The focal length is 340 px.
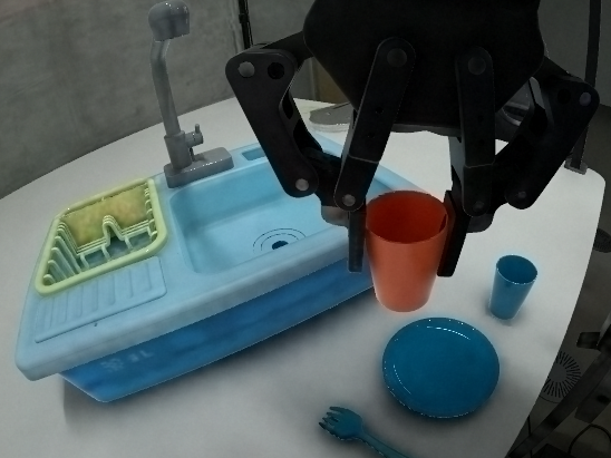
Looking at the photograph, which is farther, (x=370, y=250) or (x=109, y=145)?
(x=109, y=145)

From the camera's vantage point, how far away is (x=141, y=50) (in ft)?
3.064

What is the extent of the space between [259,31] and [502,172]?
1346 millimetres

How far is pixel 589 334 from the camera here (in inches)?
8.28

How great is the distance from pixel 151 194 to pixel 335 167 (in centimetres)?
28.8

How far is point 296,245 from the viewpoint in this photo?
25.9cm

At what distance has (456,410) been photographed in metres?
0.215

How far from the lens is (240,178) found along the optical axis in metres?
0.401

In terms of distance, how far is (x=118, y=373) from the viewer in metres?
0.238

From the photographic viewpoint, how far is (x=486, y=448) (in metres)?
0.190

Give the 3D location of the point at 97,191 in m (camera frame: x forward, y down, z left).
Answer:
(0.669, -0.082, 0.466)

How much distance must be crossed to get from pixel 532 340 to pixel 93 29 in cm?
125.2

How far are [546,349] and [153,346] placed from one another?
1.102ft

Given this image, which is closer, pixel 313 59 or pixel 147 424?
pixel 147 424

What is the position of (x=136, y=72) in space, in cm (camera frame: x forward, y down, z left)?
(95.8, -50.7, 56.2)

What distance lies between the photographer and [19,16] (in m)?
0.617

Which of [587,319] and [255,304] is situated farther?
[587,319]
